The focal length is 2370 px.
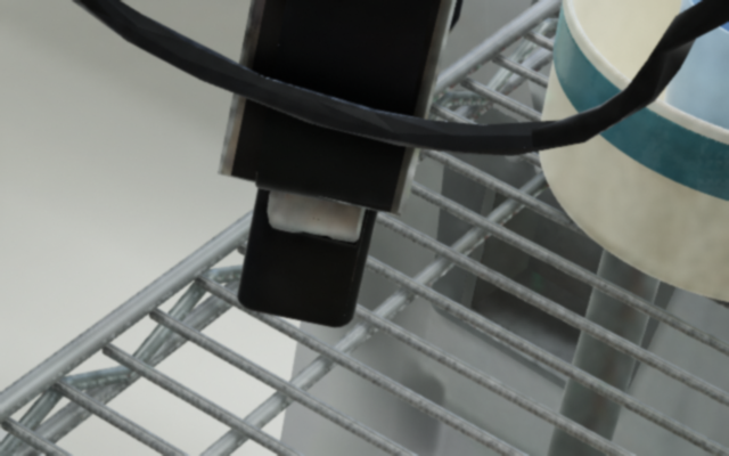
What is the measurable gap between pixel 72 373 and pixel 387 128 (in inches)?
53.33

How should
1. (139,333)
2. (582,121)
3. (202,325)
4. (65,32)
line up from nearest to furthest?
1. (582,121)
2. (202,325)
3. (139,333)
4. (65,32)

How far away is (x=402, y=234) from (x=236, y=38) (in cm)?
143.2

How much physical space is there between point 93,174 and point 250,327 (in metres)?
0.214

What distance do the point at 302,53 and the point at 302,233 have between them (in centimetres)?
5.7

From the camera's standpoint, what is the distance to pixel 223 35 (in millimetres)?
2093

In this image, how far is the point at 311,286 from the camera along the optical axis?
0.434 meters

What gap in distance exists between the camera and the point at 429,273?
667 mm

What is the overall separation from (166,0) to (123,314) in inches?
60.15

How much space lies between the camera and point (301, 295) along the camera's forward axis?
0.435m

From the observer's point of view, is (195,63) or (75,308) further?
(75,308)

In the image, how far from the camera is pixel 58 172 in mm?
1894

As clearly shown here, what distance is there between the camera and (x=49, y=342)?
1.728 metres

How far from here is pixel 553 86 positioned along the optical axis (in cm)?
68.5

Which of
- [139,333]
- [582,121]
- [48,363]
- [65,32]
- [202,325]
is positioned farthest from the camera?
[65,32]

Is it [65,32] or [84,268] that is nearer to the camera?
[84,268]

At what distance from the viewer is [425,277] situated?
0.665m

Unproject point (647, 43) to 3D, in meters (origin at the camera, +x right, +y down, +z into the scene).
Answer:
(0.089, -0.058, 0.742)

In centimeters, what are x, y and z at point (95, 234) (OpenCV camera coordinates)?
(-20.9, 0.5, 183.8)

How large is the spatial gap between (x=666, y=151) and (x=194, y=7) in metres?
1.511

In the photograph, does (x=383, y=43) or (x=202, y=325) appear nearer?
(x=383, y=43)

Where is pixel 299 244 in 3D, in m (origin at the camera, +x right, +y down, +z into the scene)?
(-0.012, 0.003, 0.429)

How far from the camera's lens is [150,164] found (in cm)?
192.3
